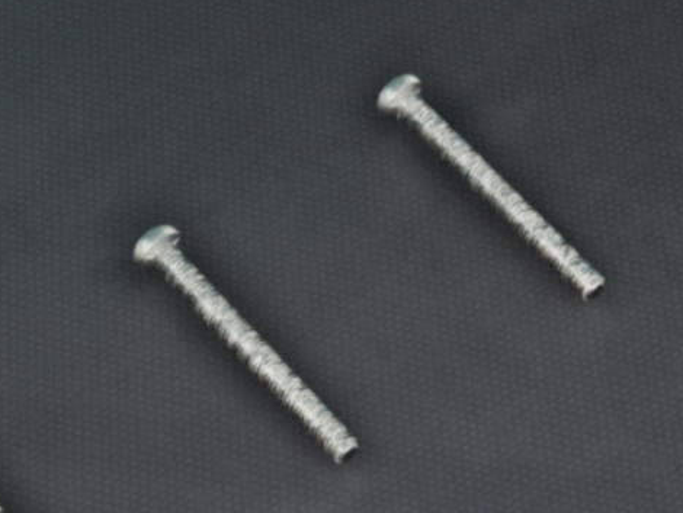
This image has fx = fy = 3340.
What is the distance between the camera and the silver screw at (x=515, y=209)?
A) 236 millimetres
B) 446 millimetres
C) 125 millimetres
B
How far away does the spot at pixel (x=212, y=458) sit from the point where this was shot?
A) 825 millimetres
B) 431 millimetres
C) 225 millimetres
B
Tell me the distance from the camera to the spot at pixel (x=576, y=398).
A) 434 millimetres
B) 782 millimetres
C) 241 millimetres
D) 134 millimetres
A
